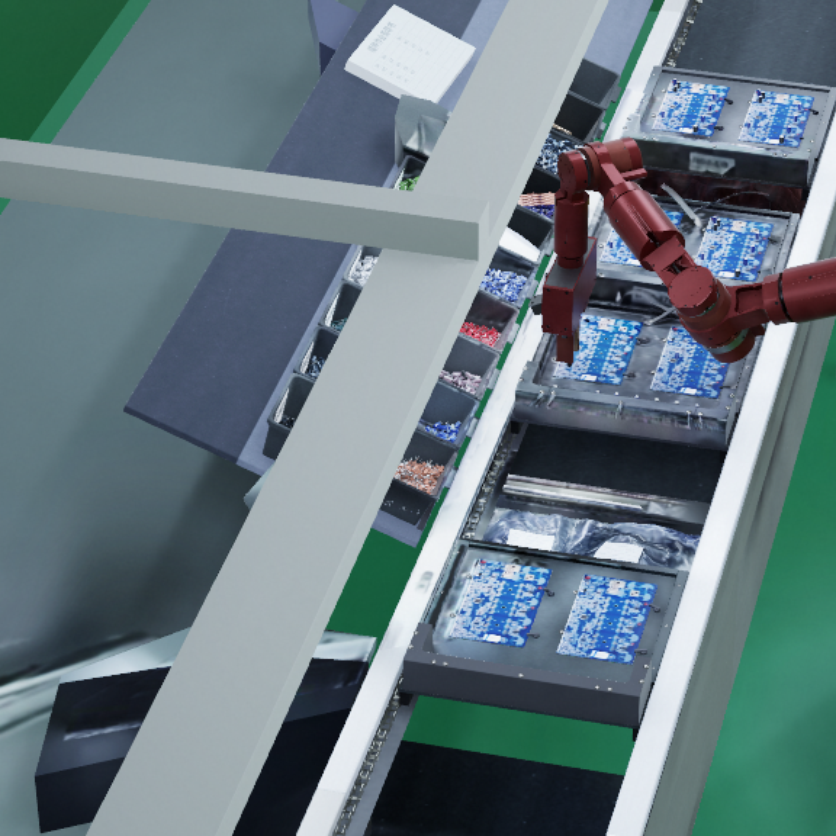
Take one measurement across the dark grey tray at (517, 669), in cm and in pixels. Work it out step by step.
Physical size: about 30.1 cm
Opposite edges: (425, 619), (663, 656)
Size in pixels = sqrt((663 - 425)^2 + (656 - 619)^2) = 241 px
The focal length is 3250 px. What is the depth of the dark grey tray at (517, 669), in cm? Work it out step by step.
Depth = focal length * physical size / size in pixels = 3250 * 30.1 / 241 = 405.9 cm
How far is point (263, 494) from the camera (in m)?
2.636
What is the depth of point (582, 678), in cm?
388.4
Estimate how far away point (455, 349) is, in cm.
450.3
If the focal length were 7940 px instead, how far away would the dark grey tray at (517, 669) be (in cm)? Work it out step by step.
Depth = focal length * physical size / size in pixels = 7940 * 30.1 / 241 = 991.7 cm
